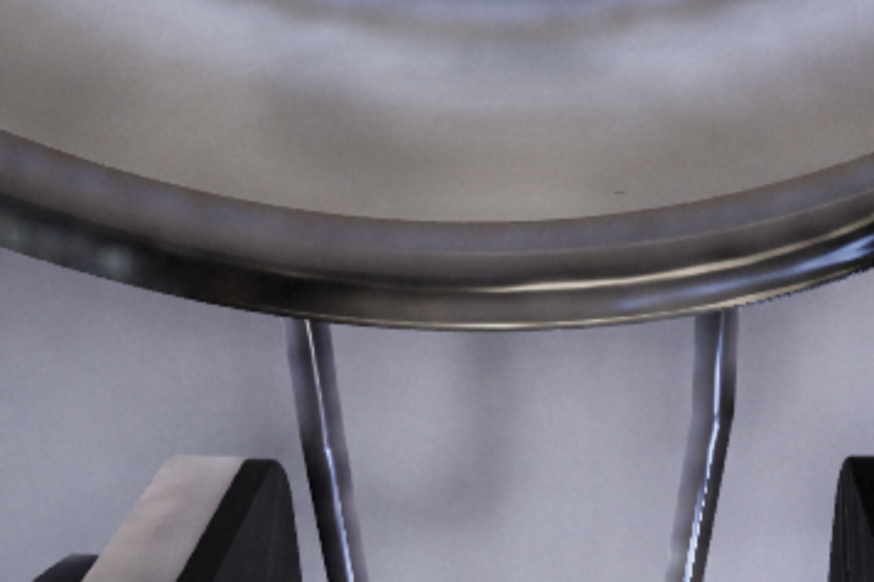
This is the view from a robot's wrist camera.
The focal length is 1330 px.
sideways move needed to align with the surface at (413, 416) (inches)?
0.5in left

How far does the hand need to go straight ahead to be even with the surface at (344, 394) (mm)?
12mm

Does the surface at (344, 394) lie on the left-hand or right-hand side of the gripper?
Left

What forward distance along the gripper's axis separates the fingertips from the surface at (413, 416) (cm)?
1.3cm

